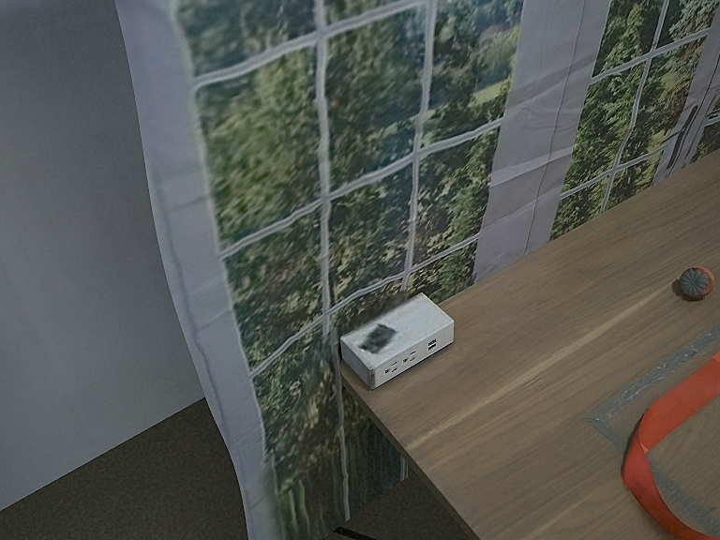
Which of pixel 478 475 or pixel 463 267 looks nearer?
pixel 478 475

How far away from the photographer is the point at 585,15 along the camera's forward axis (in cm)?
89.9

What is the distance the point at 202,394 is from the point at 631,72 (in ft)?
4.714

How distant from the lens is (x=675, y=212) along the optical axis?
1.236m

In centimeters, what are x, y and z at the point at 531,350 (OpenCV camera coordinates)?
(23.4, 11.0, 104.0)

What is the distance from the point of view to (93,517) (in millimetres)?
1825

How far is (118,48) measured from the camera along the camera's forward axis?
1408 millimetres

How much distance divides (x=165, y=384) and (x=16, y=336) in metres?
0.449

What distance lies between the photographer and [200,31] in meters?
0.600

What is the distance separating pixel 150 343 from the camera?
1.851 m

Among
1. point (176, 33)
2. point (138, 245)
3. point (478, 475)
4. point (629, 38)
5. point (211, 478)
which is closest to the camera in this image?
point (176, 33)

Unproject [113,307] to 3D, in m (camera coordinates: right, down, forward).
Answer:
(-0.566, 0.085, 1.723)

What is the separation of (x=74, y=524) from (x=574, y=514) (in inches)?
54.09

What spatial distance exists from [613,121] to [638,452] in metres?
0.472

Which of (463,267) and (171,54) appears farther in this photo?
(463,267)

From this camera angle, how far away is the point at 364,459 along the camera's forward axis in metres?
1.305

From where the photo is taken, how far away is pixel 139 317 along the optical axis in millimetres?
1785

